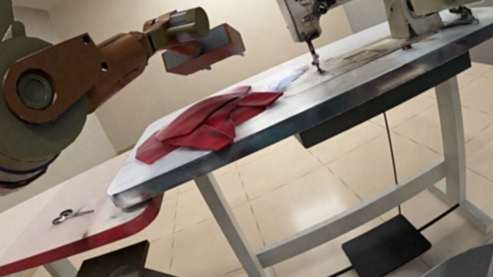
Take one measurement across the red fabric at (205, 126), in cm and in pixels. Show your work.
True size ≈ 28.1 cm
Edge pixels: (146, 163), (264, 91)
Size in the image = √((264 - 146)² + (163 - 91)²) = 138 px
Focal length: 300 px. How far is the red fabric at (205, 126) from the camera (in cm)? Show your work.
Distance from the camera = focal length × true size / size in the image = 300 × 28.1 / 138 = 61.1 cm
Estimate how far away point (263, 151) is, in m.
2.363
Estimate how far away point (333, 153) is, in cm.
182.6
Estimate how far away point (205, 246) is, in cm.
152.2
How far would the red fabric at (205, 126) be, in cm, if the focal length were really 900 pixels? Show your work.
Distance from the camera = focal length × true size / size in the image = 900 × 28.1 / 138 = 183.3 cm
